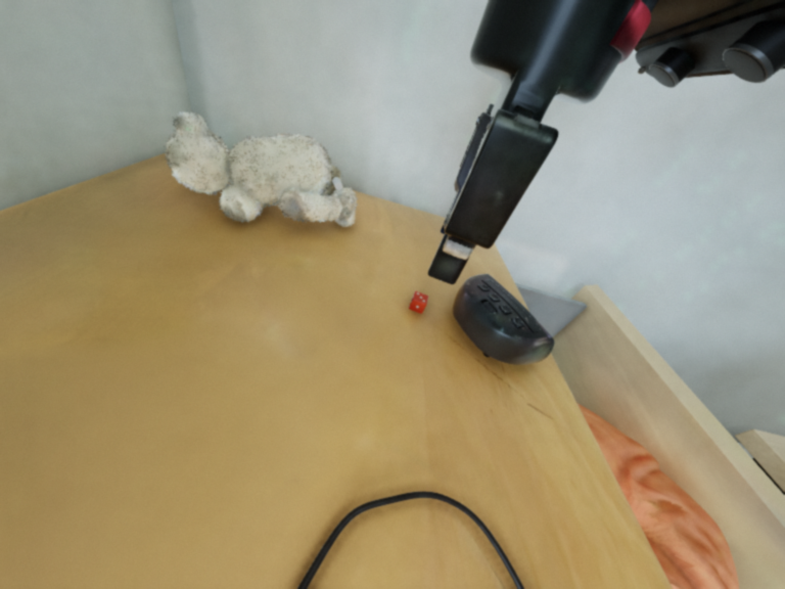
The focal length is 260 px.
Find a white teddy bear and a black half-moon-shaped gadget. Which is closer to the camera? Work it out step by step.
White teddy bear: at (284, 169), depth: about 26.8 cm
Black half-moon-shaped gadget: at (503, 325), depth: about 21.7 cm
Comparison: 21.7 < 26.8
Answer: black half-moon-shaped gadget
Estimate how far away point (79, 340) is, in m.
0.155
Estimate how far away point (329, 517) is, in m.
0.128
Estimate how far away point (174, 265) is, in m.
0.215
